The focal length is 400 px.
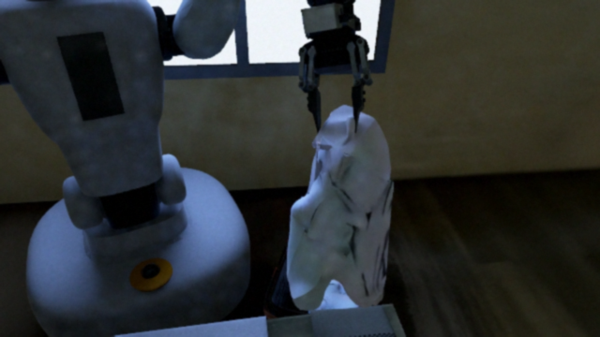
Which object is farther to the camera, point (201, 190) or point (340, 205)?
point (201, 190)

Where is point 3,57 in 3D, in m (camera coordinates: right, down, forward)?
(-0.480, -0.180, 0.649)

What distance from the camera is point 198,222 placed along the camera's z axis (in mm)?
1085

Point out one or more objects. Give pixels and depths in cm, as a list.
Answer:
- crumpled white towel [342,172]: 50.2 cm

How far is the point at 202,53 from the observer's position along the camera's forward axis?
773 mm

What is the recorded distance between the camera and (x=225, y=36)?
780mm

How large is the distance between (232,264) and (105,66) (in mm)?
557

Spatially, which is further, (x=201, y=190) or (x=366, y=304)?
(x=201, y=190)

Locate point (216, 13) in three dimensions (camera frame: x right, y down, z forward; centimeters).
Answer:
(-15.8, -29.2, 75.4)

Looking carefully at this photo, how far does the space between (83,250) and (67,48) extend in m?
0.55

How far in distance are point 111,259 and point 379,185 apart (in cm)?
75.6

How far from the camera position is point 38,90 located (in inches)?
26.36

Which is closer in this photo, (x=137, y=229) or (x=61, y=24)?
(x=61, y=24)

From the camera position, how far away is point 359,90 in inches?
20.26

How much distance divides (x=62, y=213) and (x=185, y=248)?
1.290 ft

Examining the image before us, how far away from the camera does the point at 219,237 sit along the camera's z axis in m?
1.05

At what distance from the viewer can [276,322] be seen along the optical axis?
72.1cm

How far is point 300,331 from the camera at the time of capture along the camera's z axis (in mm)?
706
